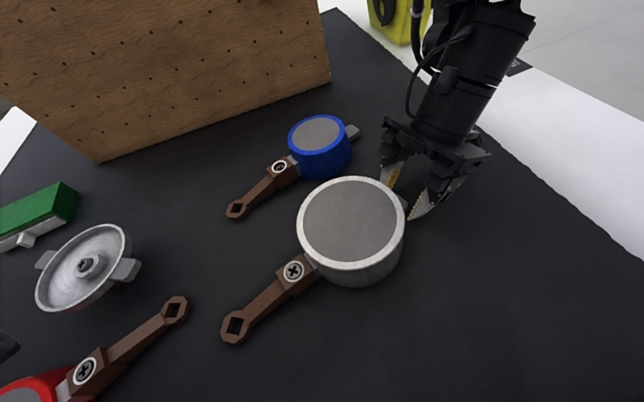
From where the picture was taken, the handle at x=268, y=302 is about 27.4cm away.
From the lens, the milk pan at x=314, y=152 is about 35.3cm away.
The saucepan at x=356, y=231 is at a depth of 25.7cm.
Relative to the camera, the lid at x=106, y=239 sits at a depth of 35.0cm.
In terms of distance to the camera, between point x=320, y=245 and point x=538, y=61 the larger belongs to point x=538, y=61.
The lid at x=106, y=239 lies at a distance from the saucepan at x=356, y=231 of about 35.4cm.
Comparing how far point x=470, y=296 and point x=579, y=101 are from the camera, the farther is point x=579, y=101.
